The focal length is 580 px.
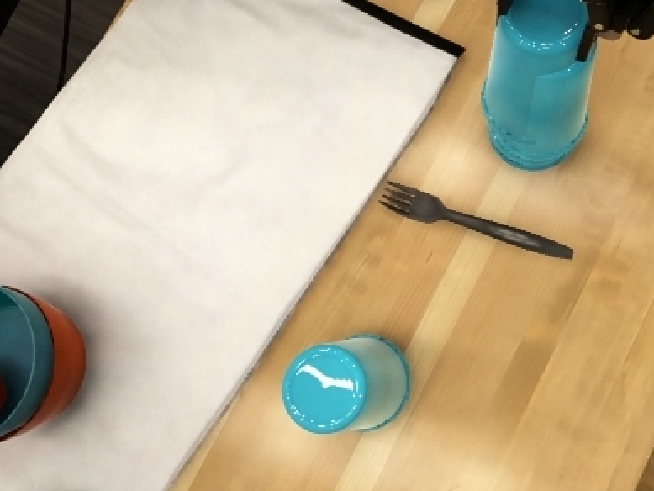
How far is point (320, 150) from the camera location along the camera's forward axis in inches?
20.22

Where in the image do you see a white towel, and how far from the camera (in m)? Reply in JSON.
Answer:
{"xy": [195, 100], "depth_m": 0.559}

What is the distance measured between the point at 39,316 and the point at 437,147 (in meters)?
0.337

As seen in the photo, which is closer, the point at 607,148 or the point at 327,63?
the point at 607,148

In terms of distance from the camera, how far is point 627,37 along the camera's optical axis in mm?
459

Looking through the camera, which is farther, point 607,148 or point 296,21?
point 296,21

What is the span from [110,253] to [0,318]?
96 mm

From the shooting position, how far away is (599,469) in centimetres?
39.9

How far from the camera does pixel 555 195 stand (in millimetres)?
450

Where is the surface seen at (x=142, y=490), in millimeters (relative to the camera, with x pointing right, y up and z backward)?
(-142, -196, -497)

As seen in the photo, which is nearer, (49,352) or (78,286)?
(49,352)

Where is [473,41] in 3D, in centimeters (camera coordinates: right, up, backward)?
(13.1, 18.1, -49.8)

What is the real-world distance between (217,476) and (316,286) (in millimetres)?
169

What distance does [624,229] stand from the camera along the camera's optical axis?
0.428 metres

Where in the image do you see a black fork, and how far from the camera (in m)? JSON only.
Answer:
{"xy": [431, 214], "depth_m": 0.475}

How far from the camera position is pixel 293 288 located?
0.492 meters

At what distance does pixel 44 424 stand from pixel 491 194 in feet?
1.367

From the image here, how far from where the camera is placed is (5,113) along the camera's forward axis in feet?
6.391

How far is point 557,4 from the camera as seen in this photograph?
0.311 m

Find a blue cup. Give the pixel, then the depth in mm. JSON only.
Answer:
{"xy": [540, 29], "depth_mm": 310}
